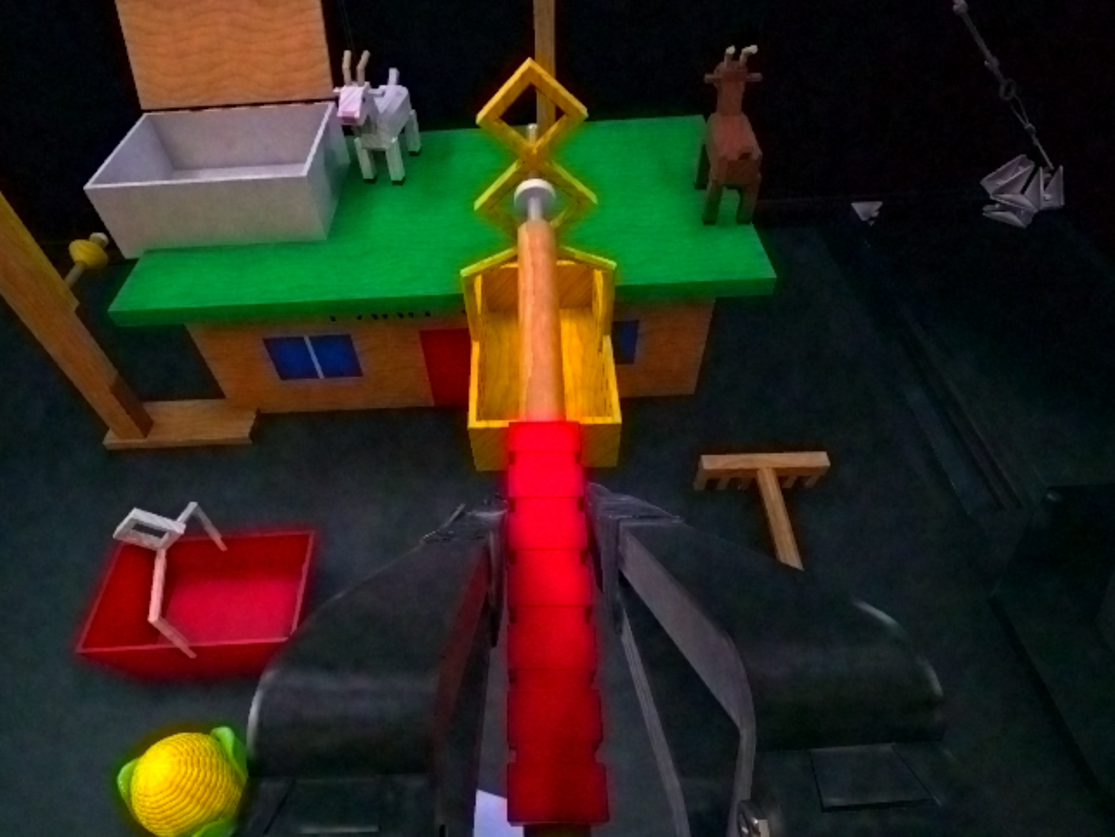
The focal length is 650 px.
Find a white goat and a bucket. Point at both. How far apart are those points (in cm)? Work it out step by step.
White goat: at (367, 108), depth ≈ 37.1 cm
Bucket: at (211, 615), depth ≈ 38.4 cm
Gap in the image plane ≈ 30.9 cm
Depth gap = 38.4 - 37.1 = 1.3 cm
Distance = √(gap in the image plane² + depth gap²) = √(30.9² + 1.3²) = 30.9 cm
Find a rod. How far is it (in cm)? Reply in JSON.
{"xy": [567, 707], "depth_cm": 11.1}
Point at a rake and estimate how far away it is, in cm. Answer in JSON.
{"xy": [742, 469], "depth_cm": 39.9}
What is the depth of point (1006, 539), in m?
0.356
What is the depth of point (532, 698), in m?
0.112
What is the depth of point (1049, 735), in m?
0.321
